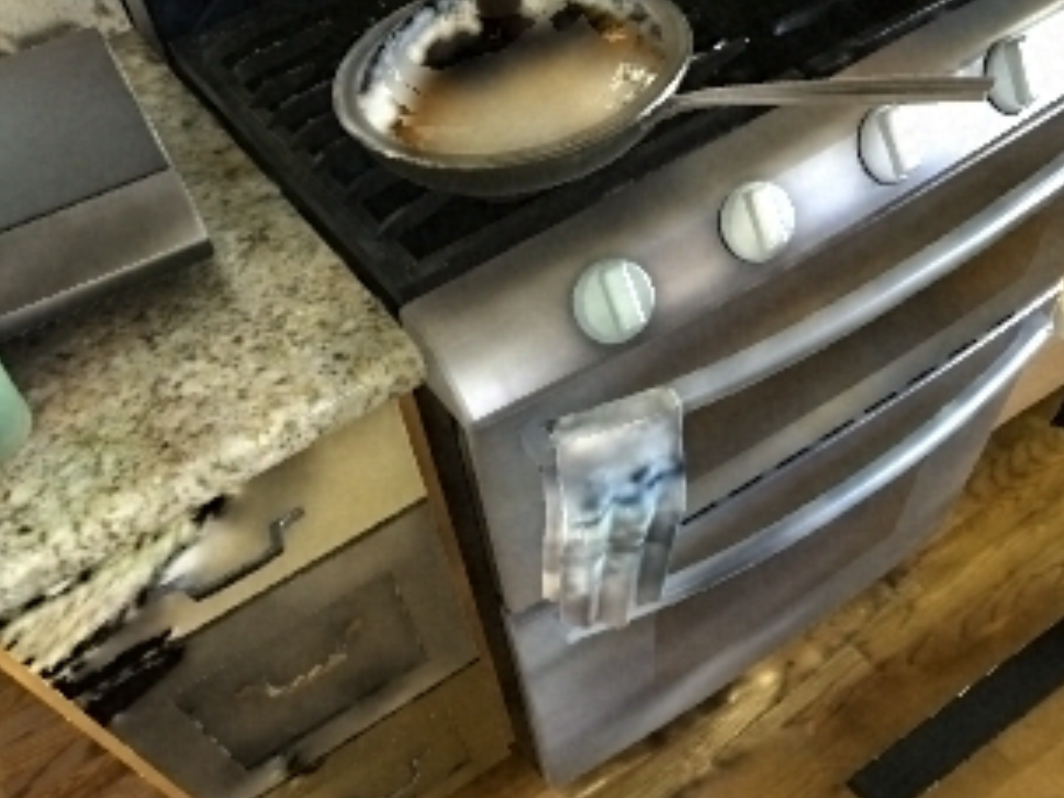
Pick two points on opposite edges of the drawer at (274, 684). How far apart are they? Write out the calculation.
Actual size: about 32.9 cm
Endpoints: (144, 760), (454, 580)
Apparent size = sqrt((454 - 144)^2 + (760 - 580)^2) = 358 px
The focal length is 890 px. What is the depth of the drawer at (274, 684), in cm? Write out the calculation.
Depth = focal length * actual size / apparent size = 890 * 32.9 / 358 = 81.8 cm
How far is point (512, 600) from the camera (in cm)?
85.1
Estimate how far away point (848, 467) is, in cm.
101.8
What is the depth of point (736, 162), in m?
0.66
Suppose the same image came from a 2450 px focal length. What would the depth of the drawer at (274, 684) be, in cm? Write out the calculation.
Depth = focal length * actual size / apparent size = 2450 * 32.9 / 358 = 225.2 cm
